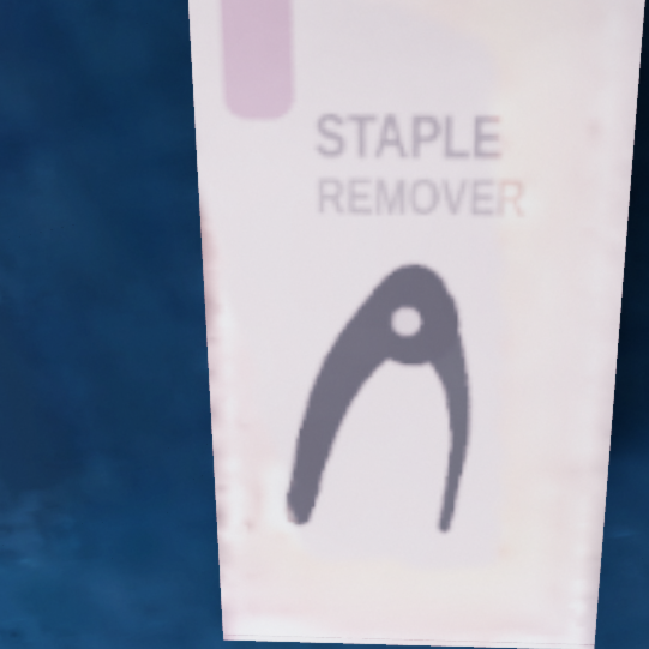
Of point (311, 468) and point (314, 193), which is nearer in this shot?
point (314, 193)

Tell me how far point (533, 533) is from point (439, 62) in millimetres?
85

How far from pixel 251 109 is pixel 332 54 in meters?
0.015

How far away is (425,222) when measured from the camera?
0.687 ft

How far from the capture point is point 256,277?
21.4cm

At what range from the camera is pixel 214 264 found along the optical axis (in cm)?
21.3

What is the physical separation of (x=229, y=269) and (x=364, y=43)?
4.2 centimetres

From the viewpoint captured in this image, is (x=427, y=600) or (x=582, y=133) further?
(x=427, y=600)

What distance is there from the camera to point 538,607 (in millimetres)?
241

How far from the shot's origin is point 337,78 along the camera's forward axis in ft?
0.655

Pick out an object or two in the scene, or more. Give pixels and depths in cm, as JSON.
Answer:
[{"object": "white box", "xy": [446, 325], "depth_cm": 21.7}]

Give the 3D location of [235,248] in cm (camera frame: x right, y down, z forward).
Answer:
(-1.4, -1.2, 21.2)

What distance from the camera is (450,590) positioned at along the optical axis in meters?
0.240

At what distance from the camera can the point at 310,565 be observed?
0.238 meters

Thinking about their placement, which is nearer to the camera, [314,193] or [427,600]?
[314,193]

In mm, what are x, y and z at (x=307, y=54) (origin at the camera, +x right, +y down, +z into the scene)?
(-3, -40, 198)

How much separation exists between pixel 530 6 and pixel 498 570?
99 mm

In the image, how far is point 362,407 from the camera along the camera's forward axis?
8.82 inches
